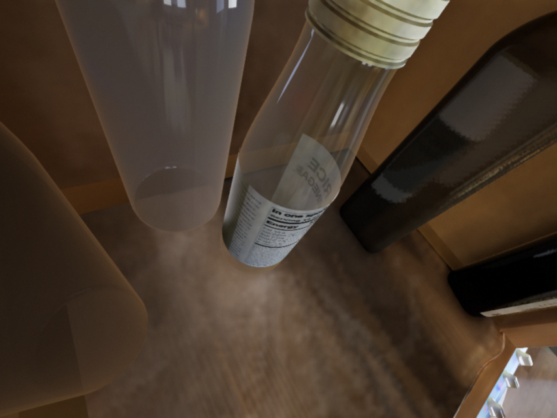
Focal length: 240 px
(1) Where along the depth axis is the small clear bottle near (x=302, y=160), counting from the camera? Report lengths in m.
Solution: 0.089
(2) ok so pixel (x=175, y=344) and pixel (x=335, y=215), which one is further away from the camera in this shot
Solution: pixel (x=335, y=215)
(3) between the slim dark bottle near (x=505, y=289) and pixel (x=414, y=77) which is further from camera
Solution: pixel (x=414, y=77)
